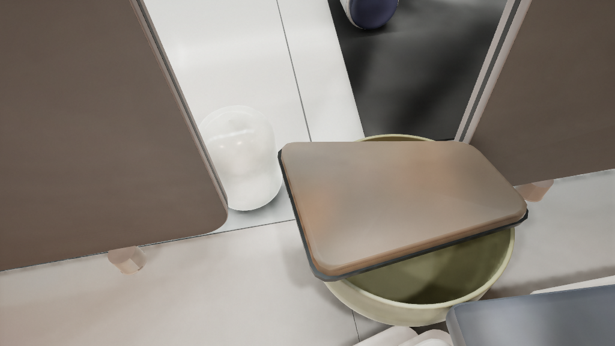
Tell me the actual length of the brown tray seen at x=333, y=205. Tell me briefly.
=> Estimated 143 millimeters.
